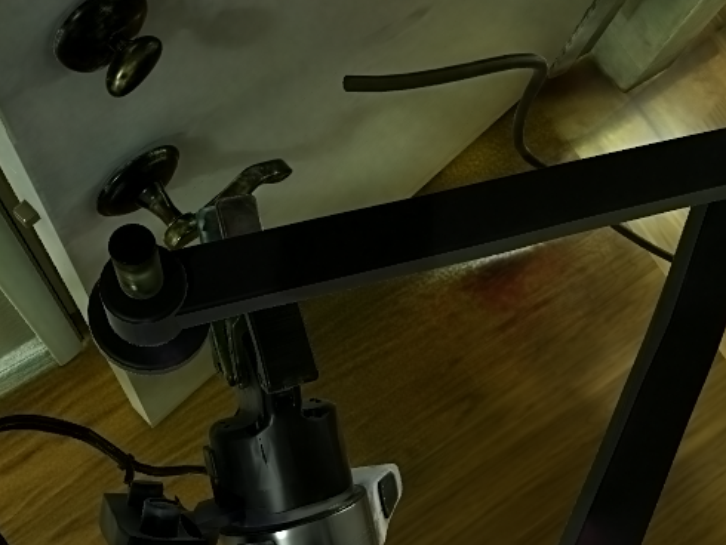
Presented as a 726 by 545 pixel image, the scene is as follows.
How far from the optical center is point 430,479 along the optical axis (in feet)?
5.181

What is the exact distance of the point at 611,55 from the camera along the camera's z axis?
5.883 feet

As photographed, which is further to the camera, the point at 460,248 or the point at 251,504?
the point at 251,504

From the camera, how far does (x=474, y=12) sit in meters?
1.048

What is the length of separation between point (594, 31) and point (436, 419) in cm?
72.9

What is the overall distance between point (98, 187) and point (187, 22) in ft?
0.466

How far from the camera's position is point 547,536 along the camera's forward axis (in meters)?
1.577

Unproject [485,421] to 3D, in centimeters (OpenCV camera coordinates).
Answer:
(19.8, 24.1, 161.7)

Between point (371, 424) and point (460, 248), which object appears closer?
point (460, 248)

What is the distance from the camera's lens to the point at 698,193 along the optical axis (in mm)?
328

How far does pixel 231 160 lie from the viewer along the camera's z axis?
823mm

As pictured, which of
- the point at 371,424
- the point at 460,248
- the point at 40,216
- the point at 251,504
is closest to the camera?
the point at 460,248

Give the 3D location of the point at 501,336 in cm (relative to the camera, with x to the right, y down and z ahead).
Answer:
(23.1, 10.7, 166.1)

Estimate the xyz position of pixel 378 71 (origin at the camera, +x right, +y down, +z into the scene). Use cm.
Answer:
(1.5, -18.9, 94.6)

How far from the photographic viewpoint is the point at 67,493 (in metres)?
1.505

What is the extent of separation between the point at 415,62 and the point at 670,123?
0.948m

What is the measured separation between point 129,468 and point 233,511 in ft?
0.440

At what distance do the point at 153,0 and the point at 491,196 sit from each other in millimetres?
278

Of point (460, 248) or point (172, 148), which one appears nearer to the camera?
point (460, 248)

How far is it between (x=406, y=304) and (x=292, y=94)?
881 mm

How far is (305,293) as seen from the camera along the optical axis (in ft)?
1.033

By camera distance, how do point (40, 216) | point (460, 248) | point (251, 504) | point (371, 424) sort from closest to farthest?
point (460, 248) → point (251, 504) → point (40, 216) → point (371, 424)

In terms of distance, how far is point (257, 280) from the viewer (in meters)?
0.302
